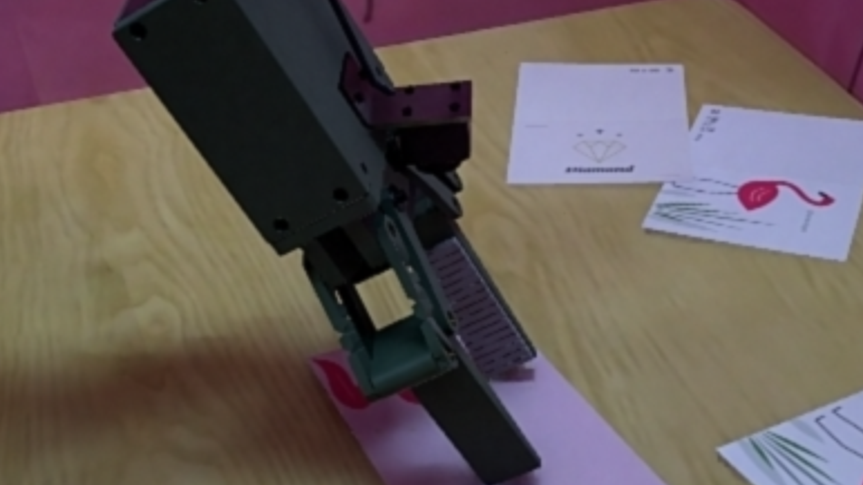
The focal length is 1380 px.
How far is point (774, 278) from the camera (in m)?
0.627
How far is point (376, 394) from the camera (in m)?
0.473
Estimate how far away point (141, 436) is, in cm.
57.6
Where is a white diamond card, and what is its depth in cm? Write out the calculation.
Location: (560, 103)
Opposite edges: (514, 122), (688, 122)
Apparent span = 688 - 514 = 174 px
Actual span ~ 9.4 cm
Depth = focal length * actual span / apparent span = 1380 * 9.4 / 174 = 74.6 cm
